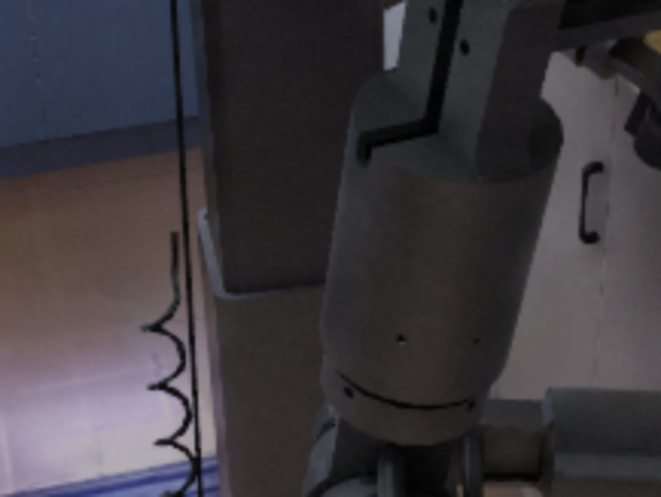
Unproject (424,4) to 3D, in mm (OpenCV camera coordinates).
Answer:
(42, -108, 742)

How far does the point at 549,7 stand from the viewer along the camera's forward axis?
694mm

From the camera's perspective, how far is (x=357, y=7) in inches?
47.17

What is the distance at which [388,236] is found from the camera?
758 mm

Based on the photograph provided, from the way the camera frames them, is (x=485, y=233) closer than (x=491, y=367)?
Yes

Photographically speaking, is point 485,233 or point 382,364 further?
point 382,364

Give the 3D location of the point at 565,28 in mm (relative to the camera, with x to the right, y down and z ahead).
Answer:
(101, -95, 730)

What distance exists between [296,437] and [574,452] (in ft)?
1.545

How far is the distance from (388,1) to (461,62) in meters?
0.851

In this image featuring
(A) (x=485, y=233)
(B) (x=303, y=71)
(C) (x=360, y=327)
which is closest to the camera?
(A) (x=485, y=233)

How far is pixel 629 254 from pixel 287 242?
87.1 centimetres

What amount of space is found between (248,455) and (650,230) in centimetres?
78.0

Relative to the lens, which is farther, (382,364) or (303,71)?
(303,71)

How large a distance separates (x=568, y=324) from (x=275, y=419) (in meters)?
1.018

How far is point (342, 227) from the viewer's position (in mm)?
786

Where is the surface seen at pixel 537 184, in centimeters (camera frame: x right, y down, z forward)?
(9.2, -2.8, 74.8)

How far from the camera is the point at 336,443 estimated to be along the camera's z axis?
88.8cm

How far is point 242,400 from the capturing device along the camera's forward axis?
4.427 feet

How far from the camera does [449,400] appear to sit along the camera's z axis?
815mm

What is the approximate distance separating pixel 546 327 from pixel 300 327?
112.9 centimetres

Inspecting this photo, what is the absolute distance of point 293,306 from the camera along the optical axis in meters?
1.310

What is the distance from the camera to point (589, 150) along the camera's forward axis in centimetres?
213.5

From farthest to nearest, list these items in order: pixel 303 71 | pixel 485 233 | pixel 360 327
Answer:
pixel 303 71 → pixel 360 327 → pixel 485 233
